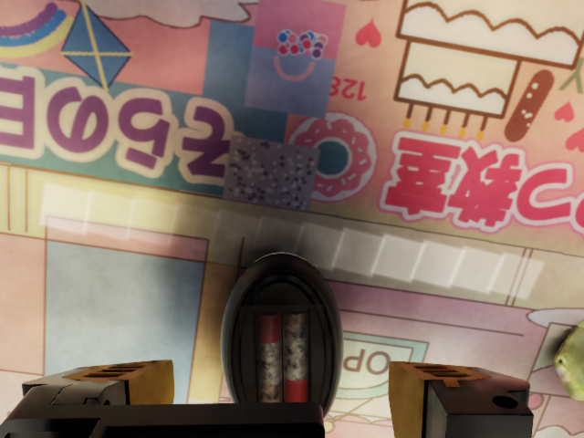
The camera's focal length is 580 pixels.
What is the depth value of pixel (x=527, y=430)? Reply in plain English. The distance from the camera to pixel (x=527, y=430) is 13.4 cm.
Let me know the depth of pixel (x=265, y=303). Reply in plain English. From the lens, pixel (x=265, y=303) is about 21.9 cm away.
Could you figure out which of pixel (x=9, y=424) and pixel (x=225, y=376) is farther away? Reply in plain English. Comparing how far pixel (x=9, y=424) and pixel (x=225, y=376) are from the camera, the farther is pixel (x=225, y=376).
